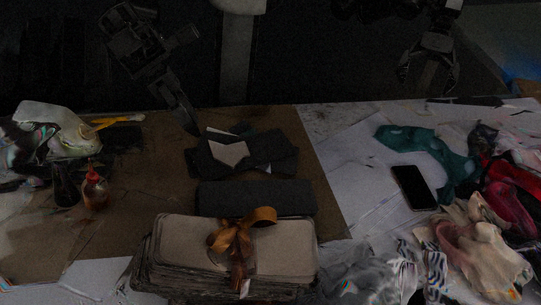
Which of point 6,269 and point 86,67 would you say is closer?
point 6,269

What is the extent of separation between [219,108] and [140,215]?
1.551ft

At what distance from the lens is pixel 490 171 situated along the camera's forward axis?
4.293 feet

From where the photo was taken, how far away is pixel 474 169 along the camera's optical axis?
4.543ft

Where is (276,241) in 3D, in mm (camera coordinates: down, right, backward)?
(177, 12, -905)

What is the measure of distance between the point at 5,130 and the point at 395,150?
107.1 centimetres

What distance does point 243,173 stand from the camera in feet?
4.123

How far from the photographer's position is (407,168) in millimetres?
1346

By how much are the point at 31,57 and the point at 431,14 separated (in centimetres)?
121.7

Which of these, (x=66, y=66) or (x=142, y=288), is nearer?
(x=142, y=288)

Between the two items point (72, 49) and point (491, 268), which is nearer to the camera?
point (491, 268)

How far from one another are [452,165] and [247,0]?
0.761 meters

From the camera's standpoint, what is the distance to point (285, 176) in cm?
126.9

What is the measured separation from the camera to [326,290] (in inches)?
38.97

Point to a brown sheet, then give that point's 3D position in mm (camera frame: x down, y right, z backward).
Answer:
(44,242), at (203, -512, -1017)

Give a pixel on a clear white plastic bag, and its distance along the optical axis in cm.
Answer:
(363, 298), 88.8 cm

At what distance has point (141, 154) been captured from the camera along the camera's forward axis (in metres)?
1.265

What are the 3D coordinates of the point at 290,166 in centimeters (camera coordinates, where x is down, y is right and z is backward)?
(3.9, 5.4, -127.9)

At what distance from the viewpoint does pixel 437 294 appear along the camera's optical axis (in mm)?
1050
